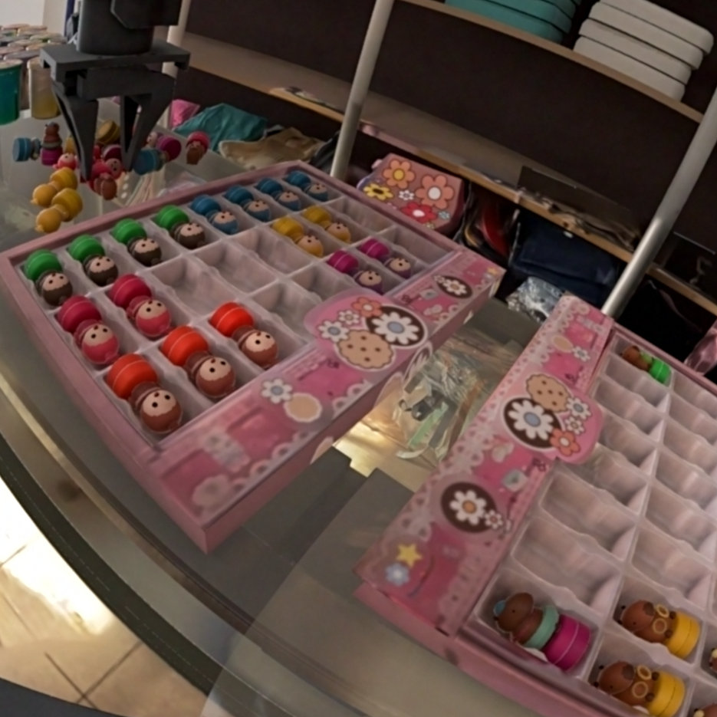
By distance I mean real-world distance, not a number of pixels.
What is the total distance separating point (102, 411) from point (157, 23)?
0.25 metres

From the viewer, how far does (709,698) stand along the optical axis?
0.14 meters

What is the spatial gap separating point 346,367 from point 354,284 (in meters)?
0.08

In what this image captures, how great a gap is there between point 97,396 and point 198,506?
67 mm

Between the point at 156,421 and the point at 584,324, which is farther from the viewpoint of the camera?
the point at 584,324

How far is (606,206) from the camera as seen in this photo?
914 millimetres

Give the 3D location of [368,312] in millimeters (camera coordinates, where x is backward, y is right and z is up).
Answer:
(-269, 5, 25)

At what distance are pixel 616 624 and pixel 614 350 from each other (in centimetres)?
22.2

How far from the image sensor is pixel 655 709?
0.428ft

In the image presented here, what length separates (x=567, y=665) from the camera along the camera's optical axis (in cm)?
14.7

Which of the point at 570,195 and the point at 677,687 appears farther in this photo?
the point at 570,195

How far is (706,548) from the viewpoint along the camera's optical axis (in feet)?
0.66

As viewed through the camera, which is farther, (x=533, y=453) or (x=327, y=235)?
(x=327, y=235)

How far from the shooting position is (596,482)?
0.24m

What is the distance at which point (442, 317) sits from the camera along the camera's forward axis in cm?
28.1

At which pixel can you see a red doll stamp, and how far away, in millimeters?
[200,360], 222 millimeters

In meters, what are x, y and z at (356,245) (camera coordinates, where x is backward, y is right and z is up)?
(-0.331, -0.002, 0.078)

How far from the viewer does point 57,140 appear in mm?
348
